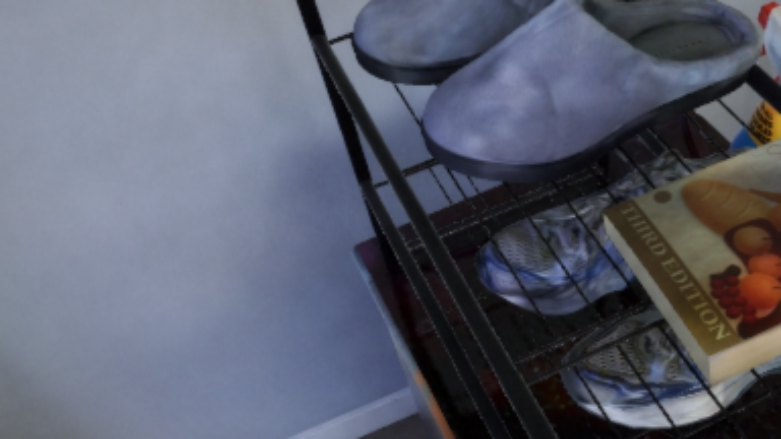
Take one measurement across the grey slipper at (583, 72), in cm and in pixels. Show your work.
Actual size ≈ 10.9 cm
Endpoints: (549, 4), (620, 144)
Size in the image = √((620 − 549)² + (144 − 4)²) = 157 px
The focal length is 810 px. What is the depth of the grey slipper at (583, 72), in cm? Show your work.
Distance from the camera = focal length × actual size / size in the image = 810 × 10.9 / 157 = 56.2 cm
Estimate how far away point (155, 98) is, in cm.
101.4
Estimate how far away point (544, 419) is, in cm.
45.8
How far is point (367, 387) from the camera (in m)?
1.638
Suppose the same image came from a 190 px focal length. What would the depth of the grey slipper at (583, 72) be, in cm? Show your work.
Distance from the camera = focal length × actual size / size in the image = 190 × 10.9 / 157 = 13.2 cm
